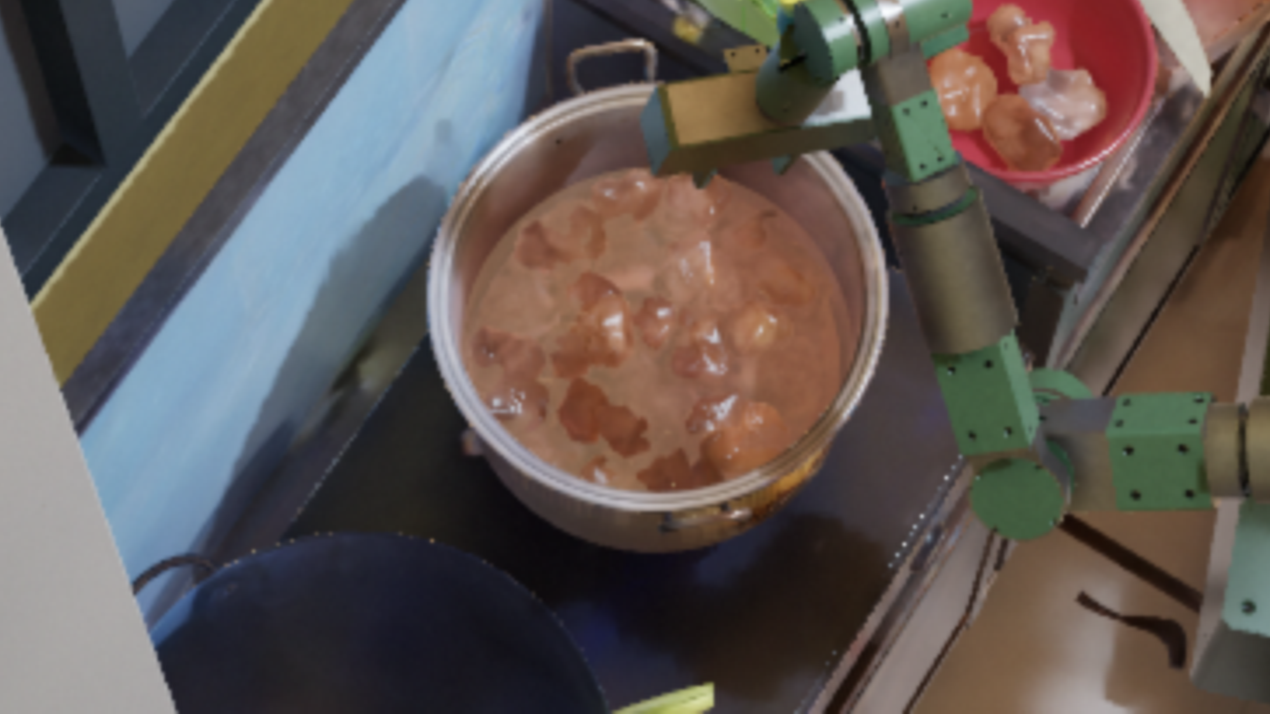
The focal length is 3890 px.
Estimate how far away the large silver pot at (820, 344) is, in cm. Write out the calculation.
Actual size ≈ 30.2 cm
Edge pixels: (455, 195), (839, 428)
Size in pixels = √((839 − 455)² + (428 − 195)²) = 449 px
Distance = focal length × actual size ÷ size in pixels = 3890 × 30.2 ÷ 449 = 261.6 cm
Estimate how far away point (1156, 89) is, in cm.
285.4
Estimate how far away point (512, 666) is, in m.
2.61
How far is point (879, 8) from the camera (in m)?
2.29
